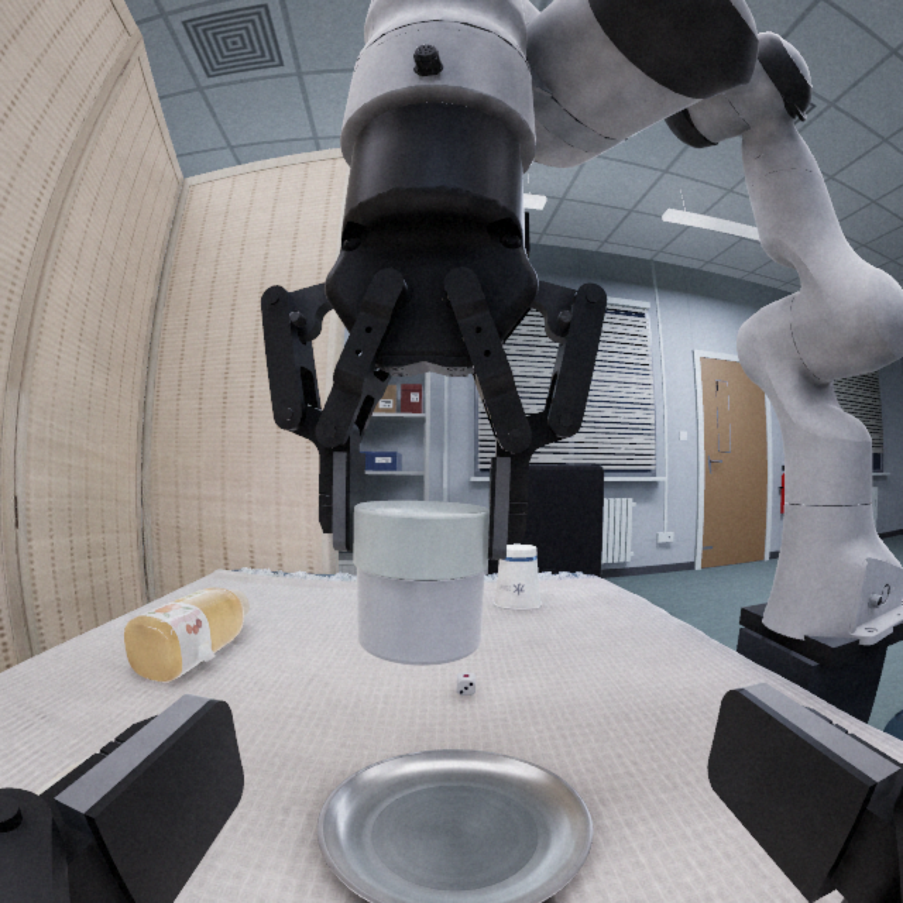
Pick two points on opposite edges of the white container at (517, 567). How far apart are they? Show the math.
Real size: about 9.1 cm
Edge pixels: (517, 544), (517, 609)
Apparent size = 609 - 544 = 65 px
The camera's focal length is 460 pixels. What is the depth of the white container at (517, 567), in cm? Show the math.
Distance from the camera = focal length * real size / apparent size = 460 * 9.1 / 65 = 64.4 cm
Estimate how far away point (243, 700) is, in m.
0.313
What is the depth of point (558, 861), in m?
0.153
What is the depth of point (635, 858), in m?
0.151
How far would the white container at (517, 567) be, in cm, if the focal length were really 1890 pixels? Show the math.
Distance from the camera = focal length * real size / apparent size = 1890 * 9.1 / 65 = 264.6 cm
